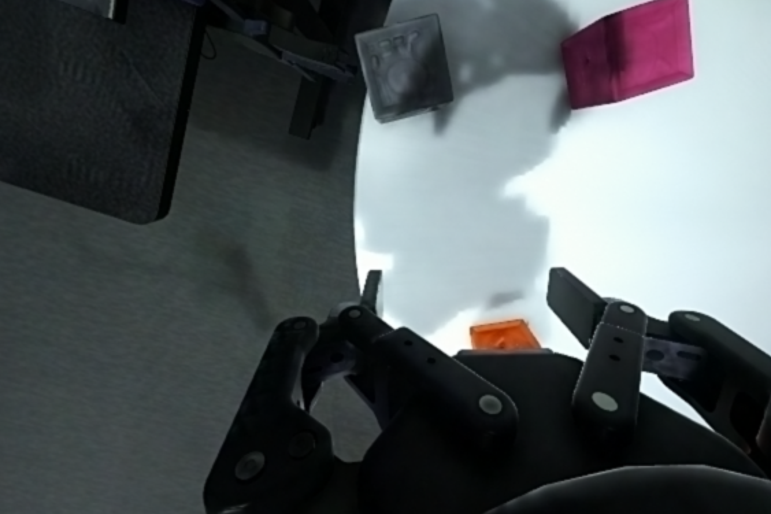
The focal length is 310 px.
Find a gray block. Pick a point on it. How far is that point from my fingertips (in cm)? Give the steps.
Where the fingertips would meet: at (460, 274), depth ≈ 17.1 cm
Gray block: at (411, 87), depth ≈ 20.1 cm
Forward = object depth - fingertip depth = 20.1 - 17.1 = 3.0 cm
Right of the fingertips ≈ -2.6 cm
Down from the fingertips ≈ -11.7 cm
Total distance = sqrt(forward^2 + right^2 + down^2) = sqrt(3.0^2 + (-2.6)^2 + (-11.7)^2) = 12.4 cm
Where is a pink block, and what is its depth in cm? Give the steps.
Position in the image: (641, 50)
Edge pixels: (617, 12), (643, 94)
Span in pixels = sqrt((643 - 617)^2 + (94 - 12)^2) = 86 px
True span ≈ 5.4 cm
Depth = focal length * true span / span in pixels = 310 * 5.4 / 86 = 19.5 cm
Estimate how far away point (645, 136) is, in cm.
26.2
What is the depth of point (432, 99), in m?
0.202
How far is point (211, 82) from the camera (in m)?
0.940
